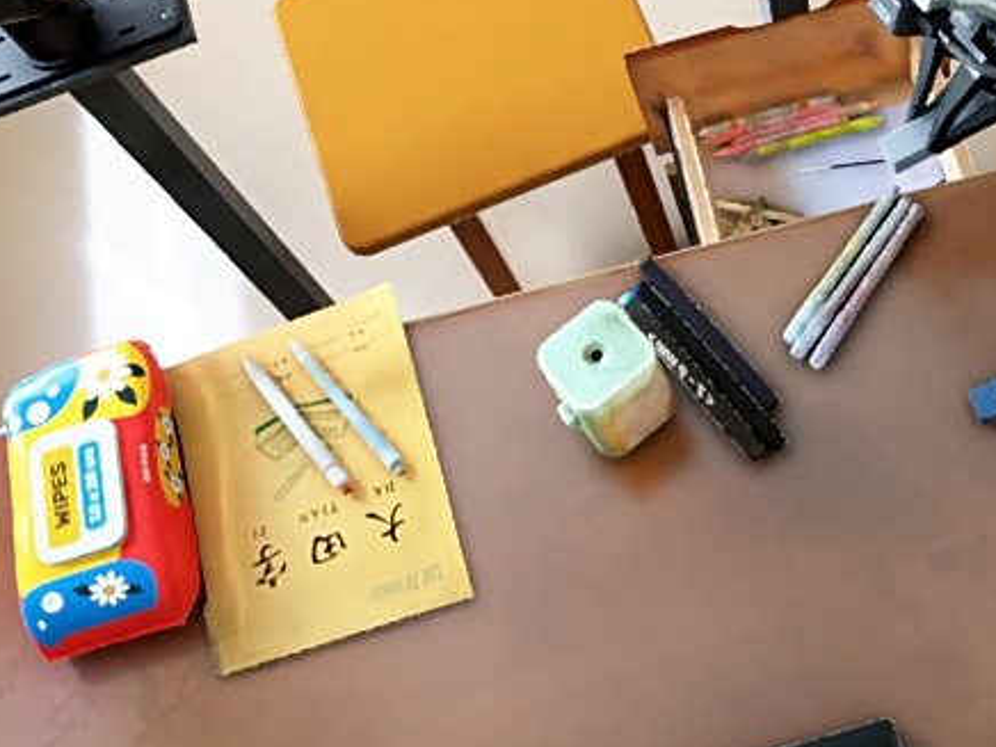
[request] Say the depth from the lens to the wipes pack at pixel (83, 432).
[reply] 1.11 m
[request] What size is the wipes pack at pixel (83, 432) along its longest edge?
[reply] 0.21 m
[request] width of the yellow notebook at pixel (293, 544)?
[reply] 0.18 m
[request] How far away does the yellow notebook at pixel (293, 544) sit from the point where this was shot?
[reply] 1.11 m
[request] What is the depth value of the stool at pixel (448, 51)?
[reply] 1.68 m
